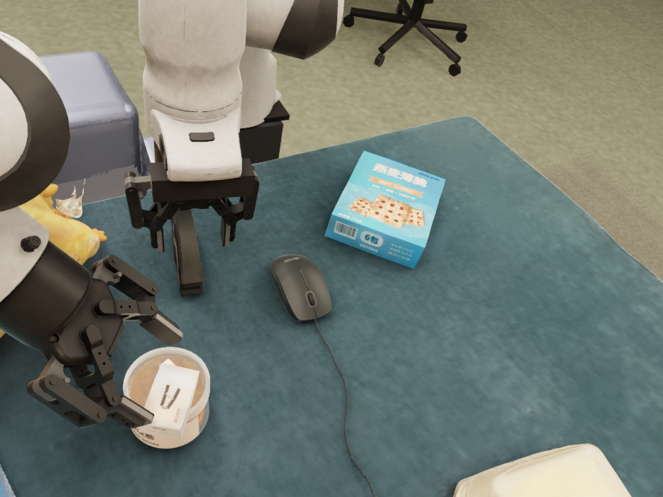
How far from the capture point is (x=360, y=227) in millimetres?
813

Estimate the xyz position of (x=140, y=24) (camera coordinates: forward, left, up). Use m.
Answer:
(0.481, 0.155, 0.181)

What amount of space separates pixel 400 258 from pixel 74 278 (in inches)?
18.46

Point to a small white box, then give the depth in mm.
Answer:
(170, 401), 544 mm

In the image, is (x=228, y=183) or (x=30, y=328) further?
(x=228, y=183)

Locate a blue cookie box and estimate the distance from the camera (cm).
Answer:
(400, 215), 83.6 cm

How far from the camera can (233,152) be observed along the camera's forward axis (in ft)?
1.70

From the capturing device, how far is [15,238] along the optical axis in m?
0.43

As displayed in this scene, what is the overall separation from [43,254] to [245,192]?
0.18 meters

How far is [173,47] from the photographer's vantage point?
1.543 ft

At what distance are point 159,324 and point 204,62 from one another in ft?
0.79

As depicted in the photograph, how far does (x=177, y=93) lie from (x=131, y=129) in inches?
19.48

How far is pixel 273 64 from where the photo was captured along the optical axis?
38.70 inches

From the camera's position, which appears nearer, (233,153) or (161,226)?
(233,153)

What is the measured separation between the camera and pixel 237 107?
545mm

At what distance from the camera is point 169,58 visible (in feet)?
1.57

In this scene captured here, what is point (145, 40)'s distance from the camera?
48.1 cm

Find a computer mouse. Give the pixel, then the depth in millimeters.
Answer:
[298, 285], 736 millimeters

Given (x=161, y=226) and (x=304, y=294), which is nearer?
(x=161, y=226)

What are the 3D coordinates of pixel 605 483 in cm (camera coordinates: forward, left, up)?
(58.2, -26.8, -23.0)
